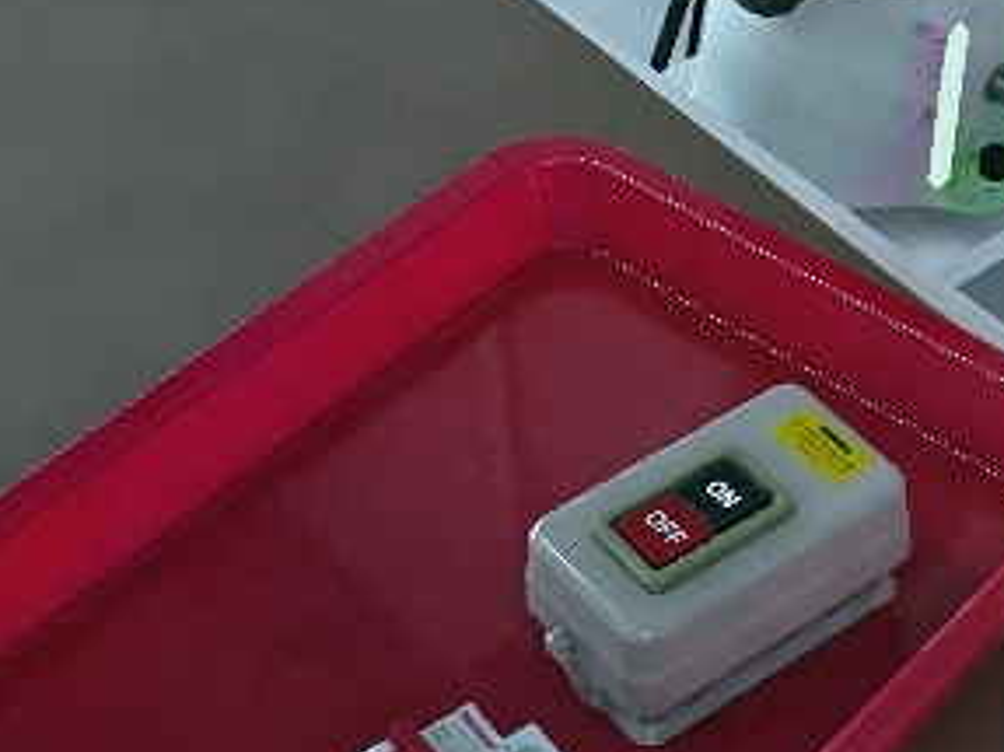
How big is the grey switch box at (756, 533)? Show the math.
Actual size ~ 11.2 cm
Endpoints: (556, 659), (883, 454)
Size in the image = sqrt((883 - 556)**2 + (659 - 454)**2) = 386 px
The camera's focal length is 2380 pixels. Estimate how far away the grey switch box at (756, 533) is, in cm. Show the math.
Depth = focal length * actual size / size in the image = 2380 * 11.2 / 386 = 69.1 cm
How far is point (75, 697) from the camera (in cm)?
69.7
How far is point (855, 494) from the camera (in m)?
0.687
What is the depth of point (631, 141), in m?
0.891
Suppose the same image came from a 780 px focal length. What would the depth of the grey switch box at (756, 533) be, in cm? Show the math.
Depth = focal length * actual size / size in the image = 780 * 11.2 / 386 = 22.6 cm
